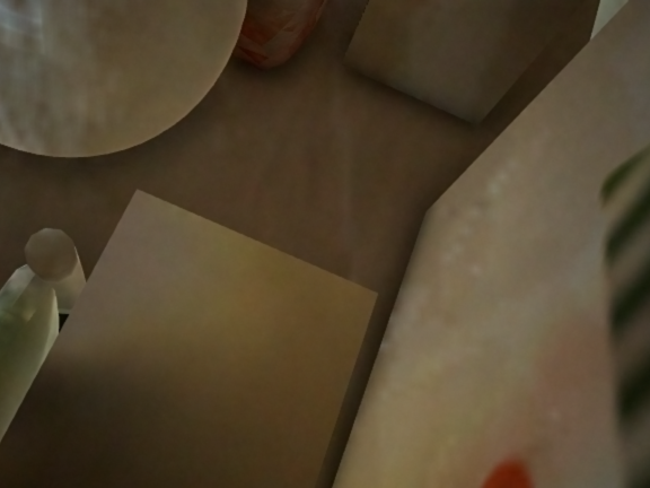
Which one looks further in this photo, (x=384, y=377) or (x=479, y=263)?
(x=384, y=377)

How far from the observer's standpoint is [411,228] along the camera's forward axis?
0.790 ft

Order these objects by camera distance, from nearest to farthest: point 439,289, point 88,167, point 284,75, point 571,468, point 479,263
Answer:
point 571,468 < point 479,263 < point 439,289 < point 88,167 < point 284,75

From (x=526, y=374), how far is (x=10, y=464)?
0.08 meters

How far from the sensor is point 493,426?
11.9 cm

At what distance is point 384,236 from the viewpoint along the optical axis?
0.24 meters

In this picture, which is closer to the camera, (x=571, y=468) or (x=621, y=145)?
(x=571, y=468)

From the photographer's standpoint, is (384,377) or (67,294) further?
(384,377)

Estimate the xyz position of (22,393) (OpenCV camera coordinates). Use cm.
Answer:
(-6.2, 3.1, 15.5)

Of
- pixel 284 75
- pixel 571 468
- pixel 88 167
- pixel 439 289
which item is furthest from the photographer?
pixel 284 75

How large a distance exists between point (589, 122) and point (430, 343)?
6.3 centimetres

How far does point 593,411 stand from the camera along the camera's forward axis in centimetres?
9.2

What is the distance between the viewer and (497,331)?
13.5 cm

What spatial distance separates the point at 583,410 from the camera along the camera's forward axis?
0.308 feet

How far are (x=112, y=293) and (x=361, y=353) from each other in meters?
0.12

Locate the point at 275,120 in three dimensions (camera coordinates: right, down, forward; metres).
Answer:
(-0.016, -0.039, 0.243)

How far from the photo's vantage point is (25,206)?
21.6 cm

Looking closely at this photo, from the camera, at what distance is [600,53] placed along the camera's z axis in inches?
5.64

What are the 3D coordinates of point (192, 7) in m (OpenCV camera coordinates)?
(-0.030, -0.054, 0.174)

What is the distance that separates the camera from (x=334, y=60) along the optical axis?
0.26m

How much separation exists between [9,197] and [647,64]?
170 millimetres

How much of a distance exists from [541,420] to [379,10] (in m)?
0.15

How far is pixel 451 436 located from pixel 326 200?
115 mm
